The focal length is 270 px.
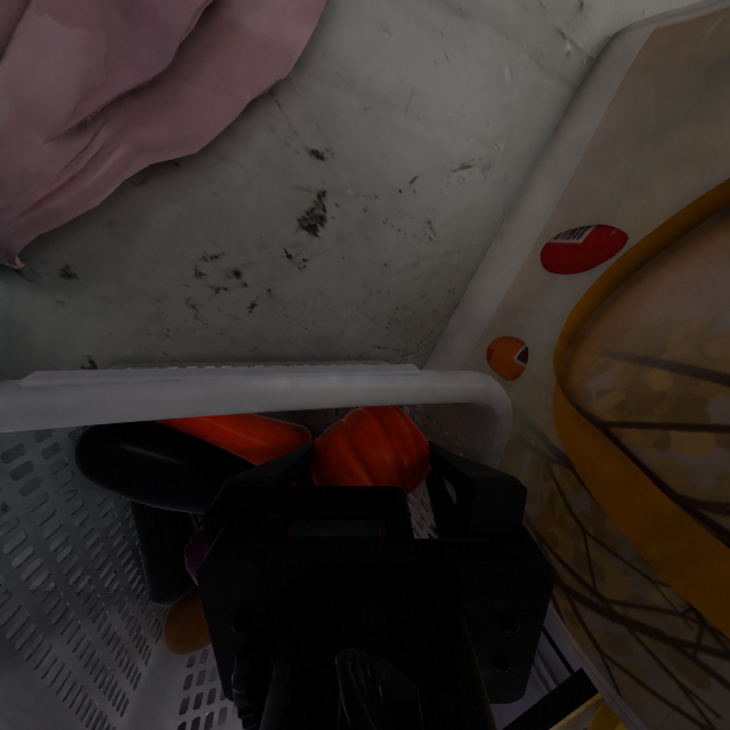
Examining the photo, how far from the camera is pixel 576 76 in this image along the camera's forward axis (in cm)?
17.9

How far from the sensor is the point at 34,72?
0.315 ft

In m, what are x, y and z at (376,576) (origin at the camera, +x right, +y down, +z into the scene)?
(0.003, 0.059, 0.075)

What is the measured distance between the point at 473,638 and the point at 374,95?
250mm

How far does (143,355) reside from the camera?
0.579ft

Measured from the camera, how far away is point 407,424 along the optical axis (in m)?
0.16

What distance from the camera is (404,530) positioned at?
0.08m

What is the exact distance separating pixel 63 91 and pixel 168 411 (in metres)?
0.13

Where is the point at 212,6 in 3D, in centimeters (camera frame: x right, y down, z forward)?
(-6.3, -14.8, 11.1)

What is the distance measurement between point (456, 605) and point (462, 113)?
249 millimetres

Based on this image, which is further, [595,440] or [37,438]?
[37,438]

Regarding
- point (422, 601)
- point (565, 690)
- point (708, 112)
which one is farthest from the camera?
point (565, 690)

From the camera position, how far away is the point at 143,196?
0.473ft

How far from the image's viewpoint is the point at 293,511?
8.9 centimetres

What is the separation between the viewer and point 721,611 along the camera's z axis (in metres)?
0.08

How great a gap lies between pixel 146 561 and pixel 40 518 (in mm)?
86

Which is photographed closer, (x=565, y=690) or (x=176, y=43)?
(x=176, y=43)
